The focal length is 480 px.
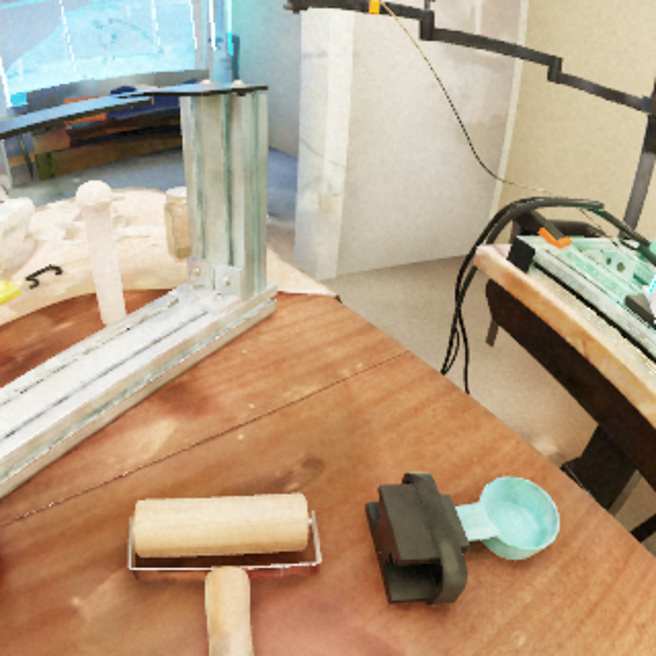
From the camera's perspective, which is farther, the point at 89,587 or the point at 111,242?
the point at 111,242

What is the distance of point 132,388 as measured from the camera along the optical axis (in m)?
0.410

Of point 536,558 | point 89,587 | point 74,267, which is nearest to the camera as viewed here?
point 89,587

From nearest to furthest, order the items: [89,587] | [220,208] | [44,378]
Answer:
[89,587], [44,378], [220,208]

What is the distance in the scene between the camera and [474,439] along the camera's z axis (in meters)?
0.432

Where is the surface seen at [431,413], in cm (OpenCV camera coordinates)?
(10.3, 8.0, 45.6)

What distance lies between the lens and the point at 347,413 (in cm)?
44.1

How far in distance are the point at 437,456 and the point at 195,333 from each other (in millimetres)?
256

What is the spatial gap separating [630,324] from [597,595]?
28.9 centimetres

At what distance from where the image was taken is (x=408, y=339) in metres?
2.002

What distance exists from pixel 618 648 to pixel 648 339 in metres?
0.309

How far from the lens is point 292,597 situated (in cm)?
27.9

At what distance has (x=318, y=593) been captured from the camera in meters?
0.284

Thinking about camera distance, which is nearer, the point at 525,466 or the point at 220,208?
the point at 525,466

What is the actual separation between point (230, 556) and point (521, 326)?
48.1cm

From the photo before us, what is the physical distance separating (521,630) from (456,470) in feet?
0.499

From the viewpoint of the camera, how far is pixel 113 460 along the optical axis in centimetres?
35.4

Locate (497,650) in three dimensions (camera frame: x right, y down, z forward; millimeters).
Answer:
(128, 208, 260)

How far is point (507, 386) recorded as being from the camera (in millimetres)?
1819

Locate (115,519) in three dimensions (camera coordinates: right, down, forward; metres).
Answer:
(-0.155, 0.141, 0.306)

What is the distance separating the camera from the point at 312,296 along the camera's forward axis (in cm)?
62.2

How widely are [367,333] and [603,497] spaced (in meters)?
0.364

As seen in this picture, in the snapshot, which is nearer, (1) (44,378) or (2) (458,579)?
(2) (458,579)
